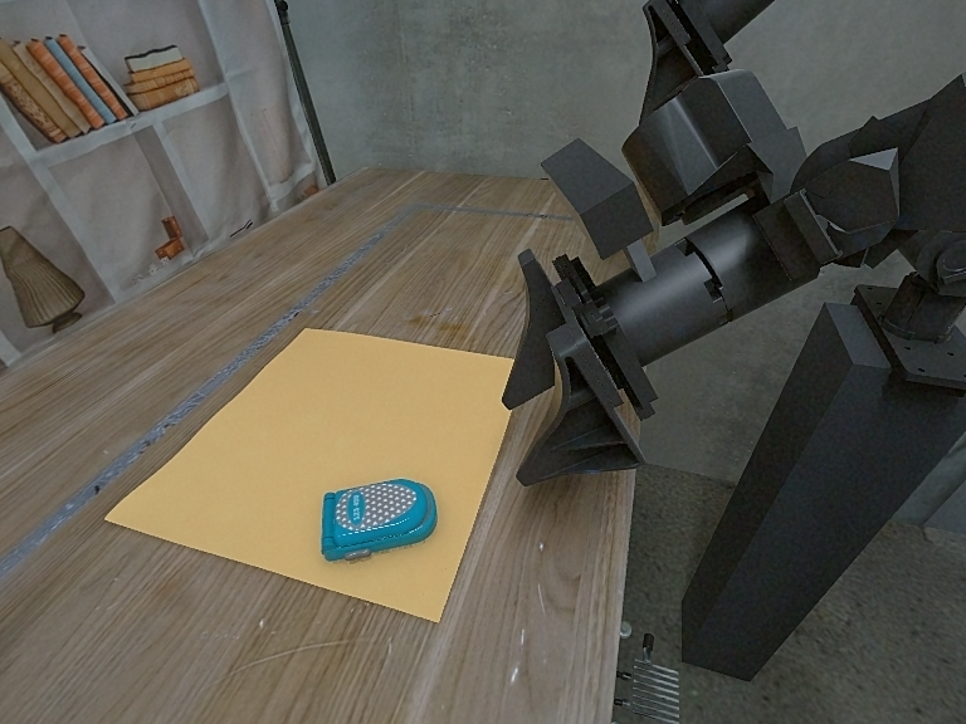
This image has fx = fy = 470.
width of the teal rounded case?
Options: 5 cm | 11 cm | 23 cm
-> 5 cm
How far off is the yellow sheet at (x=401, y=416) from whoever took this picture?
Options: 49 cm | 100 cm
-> 49 cm
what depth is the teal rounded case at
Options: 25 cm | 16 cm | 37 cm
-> 37 cm
